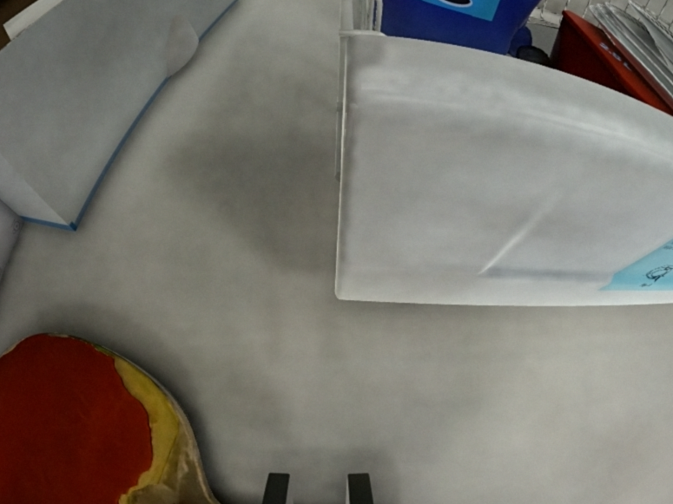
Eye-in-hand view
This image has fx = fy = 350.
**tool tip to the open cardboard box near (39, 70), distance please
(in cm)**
Looks like 22.5 cm.

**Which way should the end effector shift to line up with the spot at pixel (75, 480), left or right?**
Confirmed: left.

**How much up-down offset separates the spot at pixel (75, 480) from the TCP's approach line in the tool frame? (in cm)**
Should be 2.7 cm down.

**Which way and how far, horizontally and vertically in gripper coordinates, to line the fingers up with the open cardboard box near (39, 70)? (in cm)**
You'd move 14.1 cm left and 17.2 cm up.

